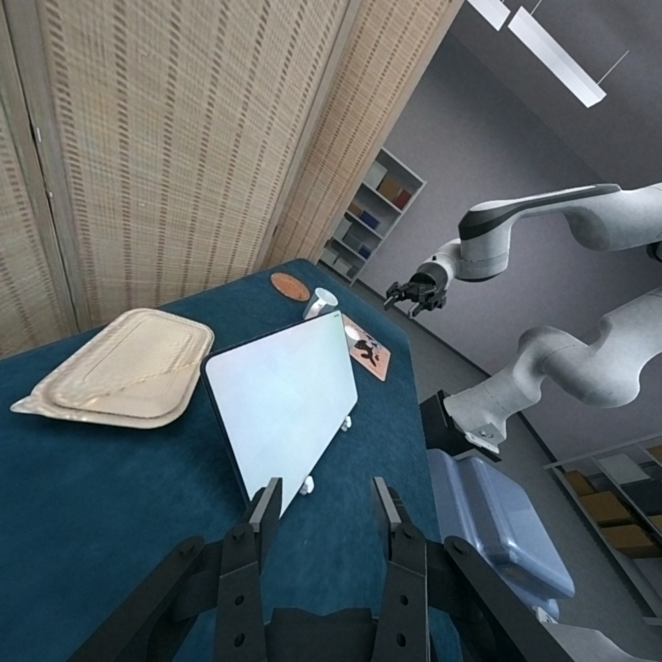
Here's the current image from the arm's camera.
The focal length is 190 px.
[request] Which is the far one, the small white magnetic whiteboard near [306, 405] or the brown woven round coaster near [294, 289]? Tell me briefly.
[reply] The brown woven round coaster, by depth.
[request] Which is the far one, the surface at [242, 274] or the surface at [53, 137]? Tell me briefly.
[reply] The surface at [242, 274], by depth.
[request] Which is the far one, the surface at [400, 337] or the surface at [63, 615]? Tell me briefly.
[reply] The surface at [400, 337], by depth.
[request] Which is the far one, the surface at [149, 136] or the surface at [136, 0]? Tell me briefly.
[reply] The surface at [149, 136], by depth.
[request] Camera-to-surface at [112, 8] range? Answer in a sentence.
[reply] I'd say 28.2 centimeters.
